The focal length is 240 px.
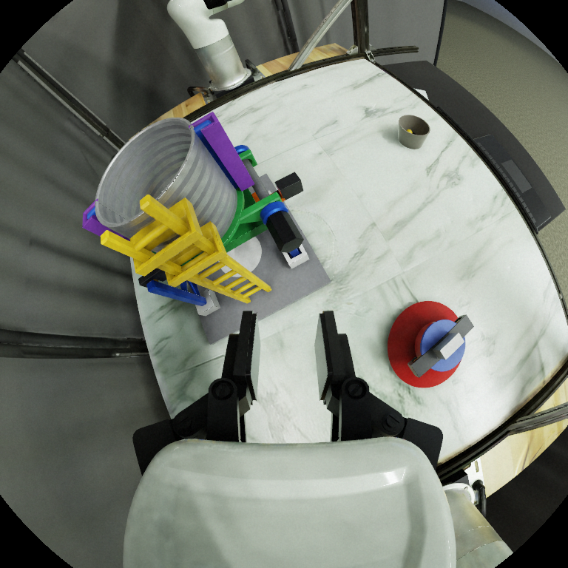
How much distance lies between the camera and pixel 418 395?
11.53 inches

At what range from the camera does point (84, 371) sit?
1.149 ft

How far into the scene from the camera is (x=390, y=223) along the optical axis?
355 millimetres

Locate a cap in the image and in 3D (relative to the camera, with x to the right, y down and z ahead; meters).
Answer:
[441,336], at (0.191, 0.064, 0.247)

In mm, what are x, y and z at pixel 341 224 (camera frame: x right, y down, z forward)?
(91, -95, 372)

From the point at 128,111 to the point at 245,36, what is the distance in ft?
1.75

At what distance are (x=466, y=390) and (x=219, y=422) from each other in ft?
1.24

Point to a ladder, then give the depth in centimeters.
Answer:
(117, 241), 12.4 centimeters

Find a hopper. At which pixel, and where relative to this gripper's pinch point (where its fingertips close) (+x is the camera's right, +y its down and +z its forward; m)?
(246,220), offset (-0.040, -0.088, 0.102)

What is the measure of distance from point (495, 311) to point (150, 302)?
613 millimetres

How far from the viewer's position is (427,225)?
13.44 inches

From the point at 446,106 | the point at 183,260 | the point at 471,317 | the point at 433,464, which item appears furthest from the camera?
the point at 446,106

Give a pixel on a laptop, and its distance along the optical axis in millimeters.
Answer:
(535,210), 445 millimeters

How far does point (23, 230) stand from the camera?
28.7cm

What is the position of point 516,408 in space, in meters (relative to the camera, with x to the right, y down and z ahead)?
(0.396, 0.212, 0.238)

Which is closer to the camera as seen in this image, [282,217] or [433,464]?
[433,464]

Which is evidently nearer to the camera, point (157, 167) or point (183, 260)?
point (183, 260)

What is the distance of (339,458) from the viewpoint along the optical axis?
0.192 feet

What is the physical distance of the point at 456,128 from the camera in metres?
0.36

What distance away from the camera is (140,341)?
20.74 inches

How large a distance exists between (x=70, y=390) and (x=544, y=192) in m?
1.42

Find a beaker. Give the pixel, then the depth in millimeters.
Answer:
(414, 125), 360 millimeters
